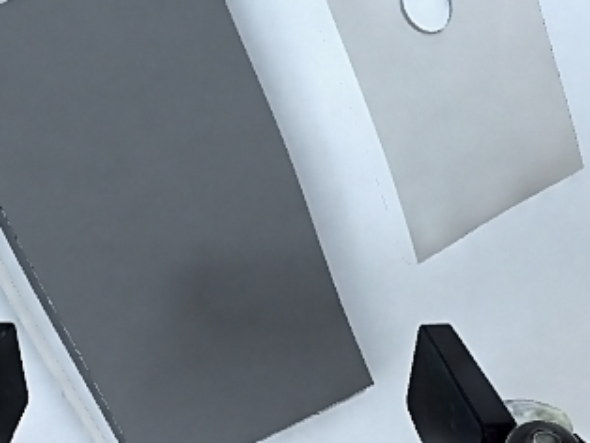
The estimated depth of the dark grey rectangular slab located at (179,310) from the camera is 18 centimeters.
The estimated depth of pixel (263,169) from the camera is 17 centimeters.
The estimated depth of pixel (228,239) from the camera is 17 centimeters.
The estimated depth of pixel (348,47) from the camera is 19 centimeters.
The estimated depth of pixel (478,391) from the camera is 10 centimeters.
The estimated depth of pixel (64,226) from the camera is 16 centimeters.
